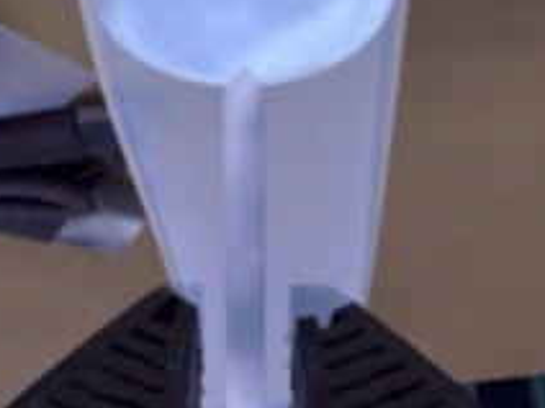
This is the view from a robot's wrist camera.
[INFO] the spot at (461,242)/the black cable at pixel (16,147) farther from lens: The spot at (461,242)
[INFO] the spot at (109,396)/the spot at (75,8) farther from lens: The spot at (75,8)
[INFO] the spot at (464,6)/the spot at (404,191) farther from lens: The spot at (404,191)
[INFO] the spot at (399,245) depth: 20.9 cm
